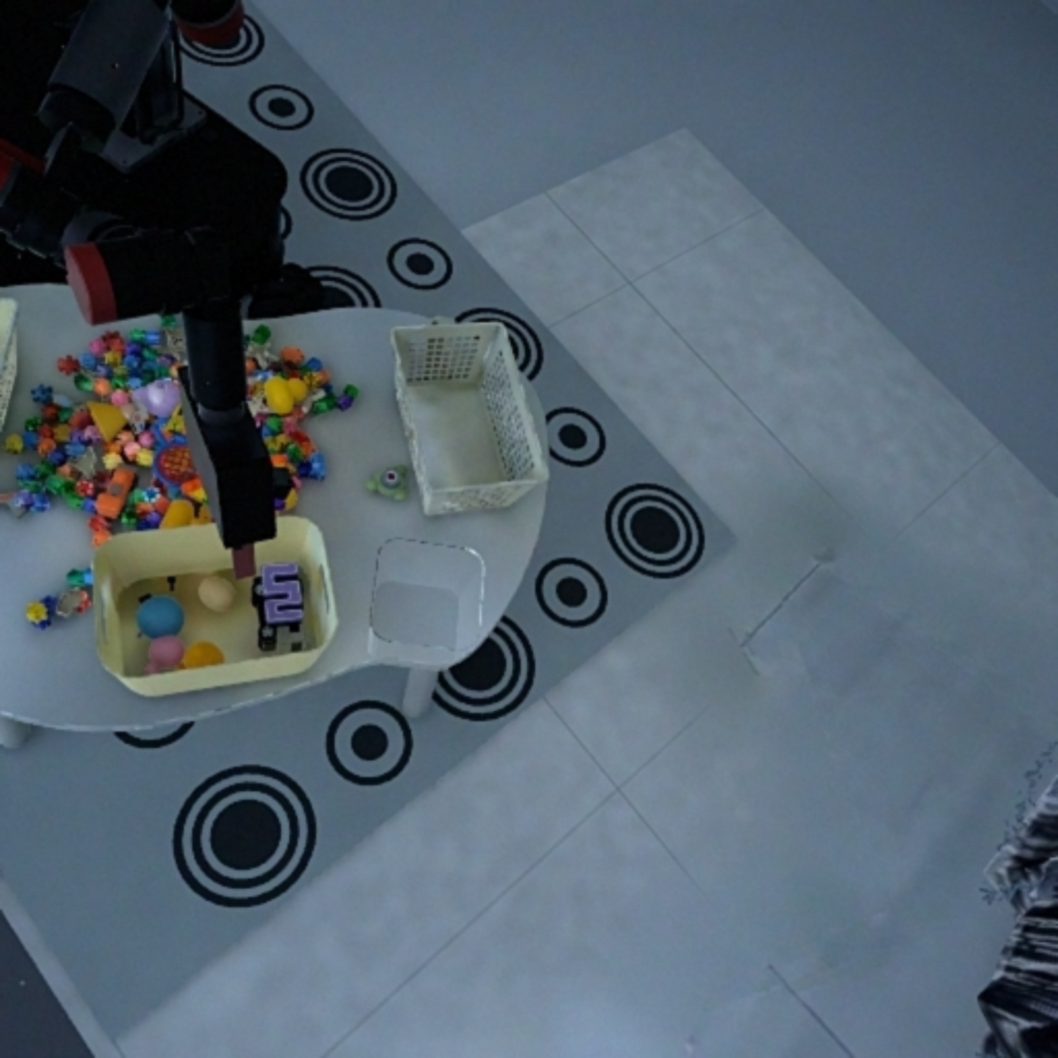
1. What is the width of the cream mesh basket seen at (x=459, y=430)?
(A) 0.075m
(B) 0.162m
B
2. Need depth of the cream mesh basket seen at (x=459, y=430) from the camera.
(A) 3.753m
(B) 2.199m
(C) 1.288m
(D) 6.406m
C
3. the depth at the purple number toy seen at (x=277, y=600)?
(A) 1.913m
(B) 1.051m
B
4. Need depth of the yellow triangular toy seen at (x=108, y=420) from the camera.
(A) 1.140m
(B) 0.526m
A
